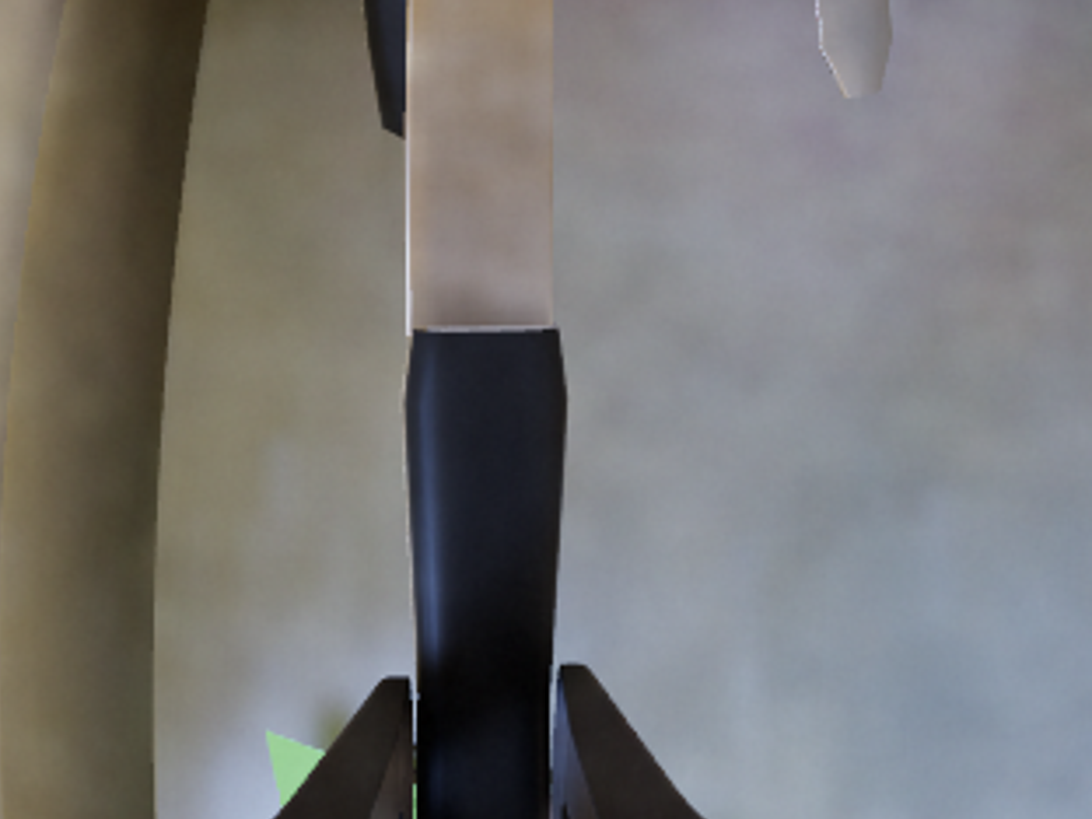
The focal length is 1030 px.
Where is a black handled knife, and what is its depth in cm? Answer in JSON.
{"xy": [498, 701], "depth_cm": 10.2}
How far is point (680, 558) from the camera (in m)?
0.263
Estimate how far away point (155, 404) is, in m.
0.314
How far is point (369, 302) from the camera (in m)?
0.290
